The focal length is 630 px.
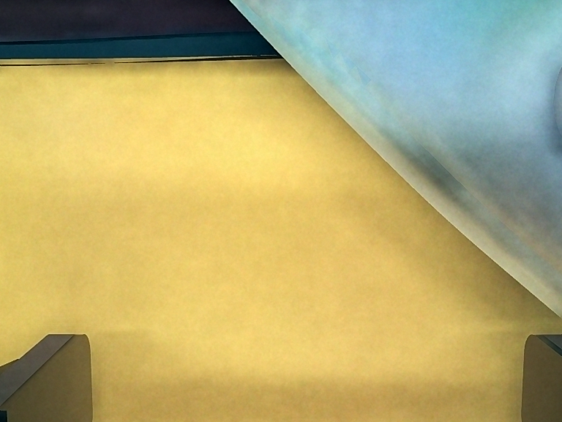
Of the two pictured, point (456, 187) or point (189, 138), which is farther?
point (189, 138)

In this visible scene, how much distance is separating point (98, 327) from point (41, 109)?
1.91 inches

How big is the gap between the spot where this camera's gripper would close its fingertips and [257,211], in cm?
3.5

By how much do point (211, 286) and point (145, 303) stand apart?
0.015 m

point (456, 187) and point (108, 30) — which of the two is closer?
point (456, 187)

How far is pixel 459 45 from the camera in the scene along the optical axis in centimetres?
9.0

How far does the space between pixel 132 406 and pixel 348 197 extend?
67mm

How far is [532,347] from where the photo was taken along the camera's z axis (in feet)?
0.392

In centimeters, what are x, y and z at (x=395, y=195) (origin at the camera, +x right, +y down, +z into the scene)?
(2.5, -0.3, 13.5)

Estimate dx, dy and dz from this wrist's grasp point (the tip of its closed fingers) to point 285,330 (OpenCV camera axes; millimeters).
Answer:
(-4, -7, 8)

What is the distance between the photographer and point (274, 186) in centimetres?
13.5

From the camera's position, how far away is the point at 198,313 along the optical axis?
138 mm

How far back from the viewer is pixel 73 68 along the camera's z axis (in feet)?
0.432

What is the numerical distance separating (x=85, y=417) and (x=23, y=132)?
0.197ft

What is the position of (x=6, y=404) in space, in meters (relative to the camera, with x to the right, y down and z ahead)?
(-0.038, 0.027, 0.088)

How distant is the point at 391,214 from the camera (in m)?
0.135

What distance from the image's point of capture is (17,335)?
0.138 m

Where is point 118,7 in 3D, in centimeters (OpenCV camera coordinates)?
(-3.4, -4.2, 13.0)

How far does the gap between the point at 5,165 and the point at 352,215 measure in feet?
0.246

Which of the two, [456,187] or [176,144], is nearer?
[456,187]

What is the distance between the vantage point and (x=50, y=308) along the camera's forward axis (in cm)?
13.8

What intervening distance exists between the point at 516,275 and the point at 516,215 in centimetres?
1.8

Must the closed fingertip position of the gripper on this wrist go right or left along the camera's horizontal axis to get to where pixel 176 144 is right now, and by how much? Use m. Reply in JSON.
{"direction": "left", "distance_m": 0.027}

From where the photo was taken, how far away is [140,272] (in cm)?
13.7
